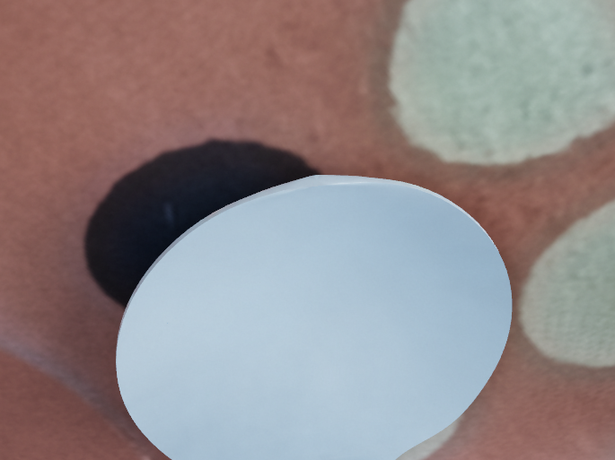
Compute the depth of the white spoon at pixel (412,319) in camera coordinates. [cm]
13.3 centimeters.
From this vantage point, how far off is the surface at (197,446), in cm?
13.8 centimeters.
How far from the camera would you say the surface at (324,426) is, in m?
0.145 meters.
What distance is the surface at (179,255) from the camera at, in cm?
10.9 centimeters.
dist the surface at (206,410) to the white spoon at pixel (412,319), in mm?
34 millimeters.
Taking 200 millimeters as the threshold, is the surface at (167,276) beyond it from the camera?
No.
